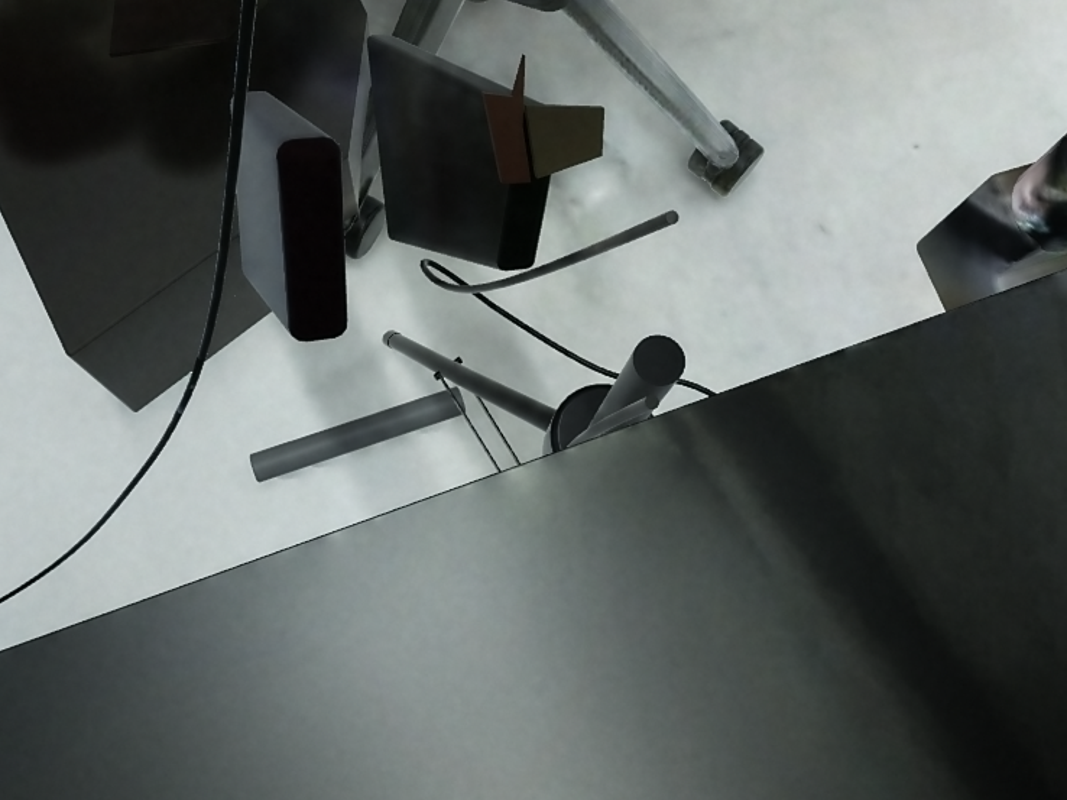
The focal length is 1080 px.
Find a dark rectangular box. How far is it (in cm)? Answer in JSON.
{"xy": [434, 171], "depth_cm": 70.4}
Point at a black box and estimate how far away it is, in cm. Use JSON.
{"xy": [307, 187], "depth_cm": 49.5}
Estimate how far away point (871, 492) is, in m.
0.304
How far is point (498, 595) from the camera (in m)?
0.291
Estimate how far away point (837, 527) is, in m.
0.300
